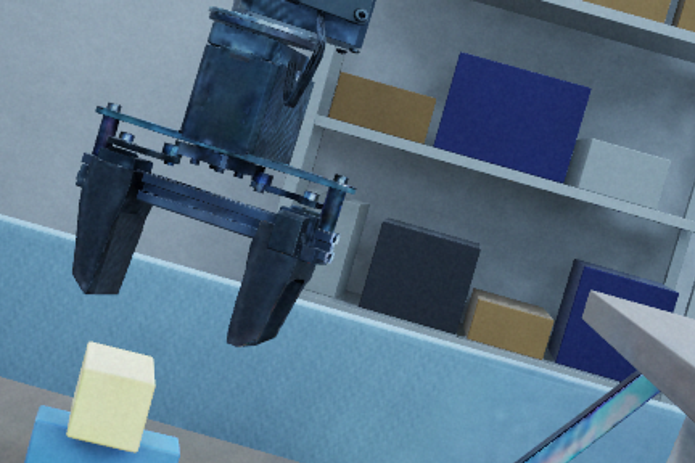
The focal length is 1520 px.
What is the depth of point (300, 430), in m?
1.018
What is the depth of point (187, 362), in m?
1.016
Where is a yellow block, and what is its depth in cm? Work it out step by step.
Location: (118, 376)
Edges: (75, 388), (149, 406)
Size in pixels = √((149 − 75)² + (406 − 388)²) = 76 px
Actual size ≈ 3.0 cm
Distance = focal length × actual size / size in pixels = 1520 × 3.0 / 76 = 60.0 cm
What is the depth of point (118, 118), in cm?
54.5
